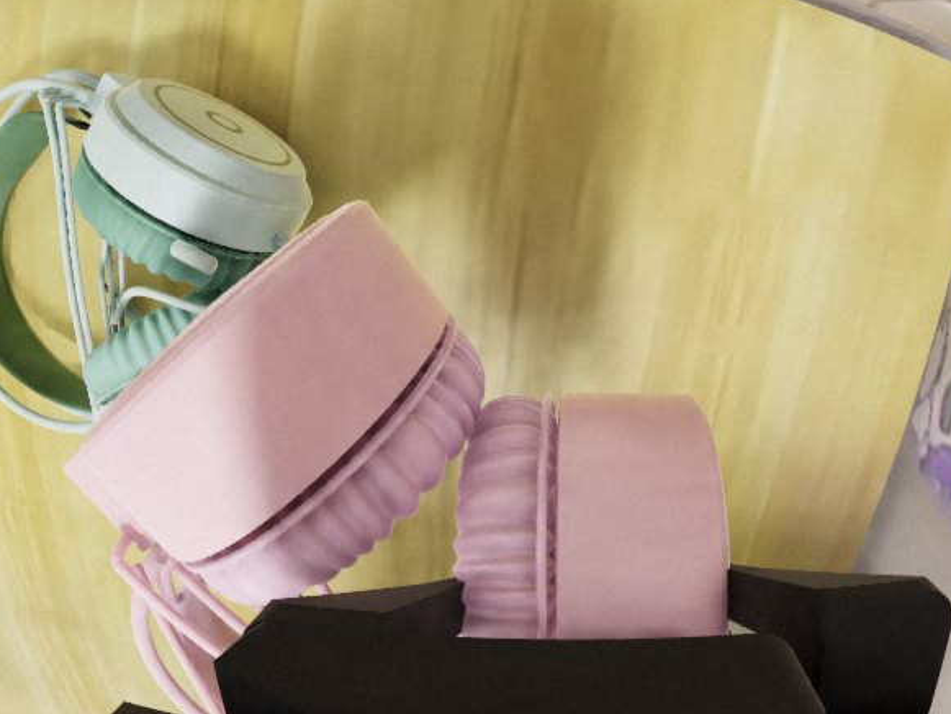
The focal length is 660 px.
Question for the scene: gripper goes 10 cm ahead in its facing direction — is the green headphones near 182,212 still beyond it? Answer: no
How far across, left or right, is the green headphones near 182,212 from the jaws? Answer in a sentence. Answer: It's 13.4 cm to the left.
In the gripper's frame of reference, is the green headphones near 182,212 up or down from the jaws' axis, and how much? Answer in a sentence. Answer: Moving 9.9 cm up aligns it.
